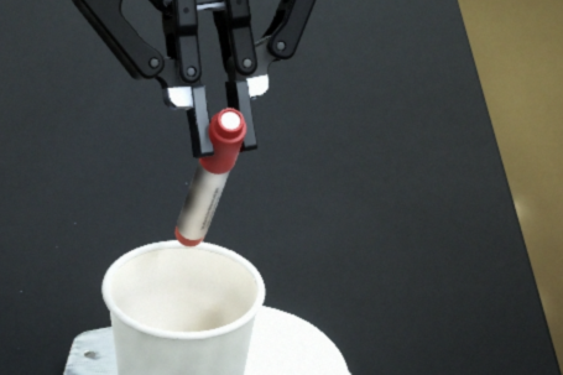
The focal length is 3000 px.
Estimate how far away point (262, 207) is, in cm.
193.1
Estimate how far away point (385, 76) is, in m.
2.066
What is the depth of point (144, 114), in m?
2.019
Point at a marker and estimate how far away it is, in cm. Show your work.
Position in the image: (194, 233)
Opposite edges: (184, 200), (215, 211)
Apparent span = √((215 - 184)² + (211 - 200)²) = 33 px
Physical span ≈ 1.7 cm
Depth = focal length · physical span / apparent span = 3000 · 1.7 / 33 = 154.5 cm
